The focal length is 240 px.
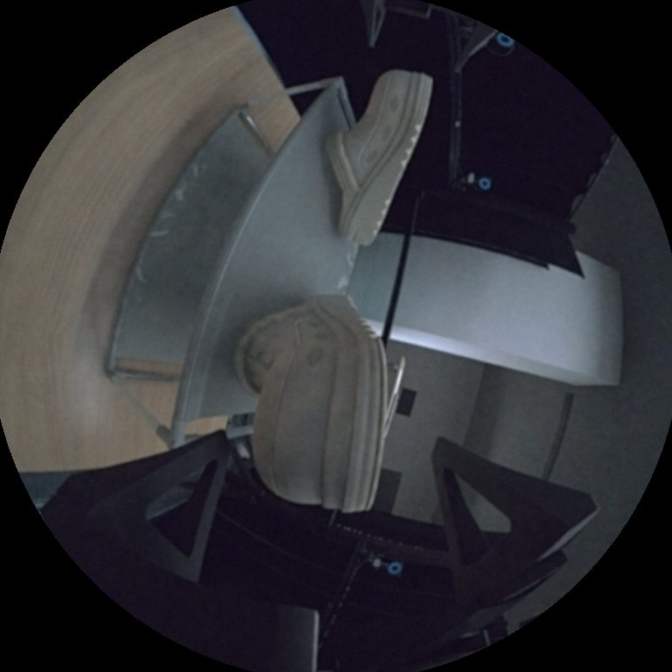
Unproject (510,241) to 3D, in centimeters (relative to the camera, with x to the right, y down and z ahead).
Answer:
(102.8, -55.9, 106.3)

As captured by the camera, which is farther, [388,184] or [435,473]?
[388,184]

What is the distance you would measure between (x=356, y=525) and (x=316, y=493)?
59.02 inches

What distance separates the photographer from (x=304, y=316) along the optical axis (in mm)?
209

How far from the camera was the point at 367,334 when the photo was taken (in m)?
0.131

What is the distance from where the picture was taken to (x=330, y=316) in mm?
197

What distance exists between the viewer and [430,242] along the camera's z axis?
1.732m

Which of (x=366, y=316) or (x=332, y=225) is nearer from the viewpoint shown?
(x=332, y=225)

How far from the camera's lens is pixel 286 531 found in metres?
1.153

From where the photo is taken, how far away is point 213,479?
0.080 metres

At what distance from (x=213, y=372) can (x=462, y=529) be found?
7.87 inches

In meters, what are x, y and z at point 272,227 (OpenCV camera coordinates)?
(-0.060, -0.104, 0.206)

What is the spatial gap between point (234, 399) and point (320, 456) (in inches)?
6.51

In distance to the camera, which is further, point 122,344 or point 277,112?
point 277,112

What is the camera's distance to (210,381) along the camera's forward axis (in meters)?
0.180

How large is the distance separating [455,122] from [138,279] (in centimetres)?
129.0

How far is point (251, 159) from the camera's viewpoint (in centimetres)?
34.4

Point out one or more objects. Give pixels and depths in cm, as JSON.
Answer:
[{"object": "beige clog", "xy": [293, 358], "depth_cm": 11.5}]
